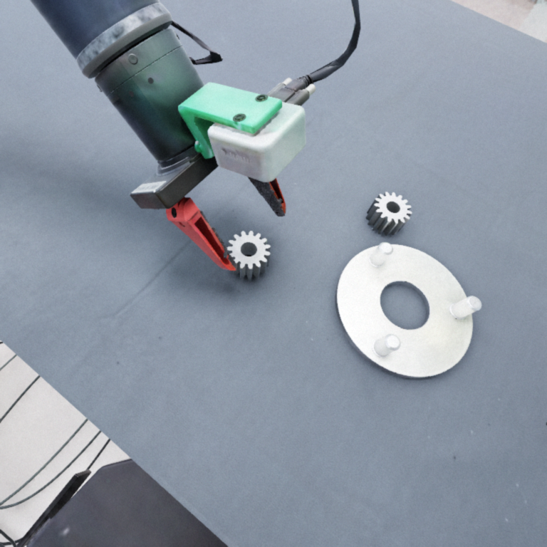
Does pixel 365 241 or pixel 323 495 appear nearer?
pixel 323 495

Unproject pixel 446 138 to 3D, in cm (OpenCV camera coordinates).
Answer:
(24.0, -18.7, 43.1)

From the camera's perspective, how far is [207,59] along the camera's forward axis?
0.210 metres

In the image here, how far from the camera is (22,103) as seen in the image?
0.380 meters

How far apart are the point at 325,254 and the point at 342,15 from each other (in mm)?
481

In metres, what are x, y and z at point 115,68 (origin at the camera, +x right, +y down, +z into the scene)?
(-0.086, -0.112, 0.169)

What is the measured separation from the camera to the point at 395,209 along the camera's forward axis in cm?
34.5

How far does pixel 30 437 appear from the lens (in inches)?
38.66

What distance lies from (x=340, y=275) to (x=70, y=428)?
3.659ft

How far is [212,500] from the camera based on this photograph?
232mm

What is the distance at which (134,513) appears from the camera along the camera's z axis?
679 mm

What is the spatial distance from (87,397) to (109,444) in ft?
3.101

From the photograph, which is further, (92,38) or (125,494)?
(125,494)

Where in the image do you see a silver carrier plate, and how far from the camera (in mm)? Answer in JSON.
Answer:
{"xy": [352, 301], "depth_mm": 303}

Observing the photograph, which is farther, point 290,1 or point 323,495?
point 290,1

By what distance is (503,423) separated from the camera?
0.907 ft

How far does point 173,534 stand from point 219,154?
2.700 feet

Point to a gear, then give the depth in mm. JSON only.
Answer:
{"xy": [384, 210], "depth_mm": 333}

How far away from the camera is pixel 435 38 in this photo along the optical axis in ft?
1.769
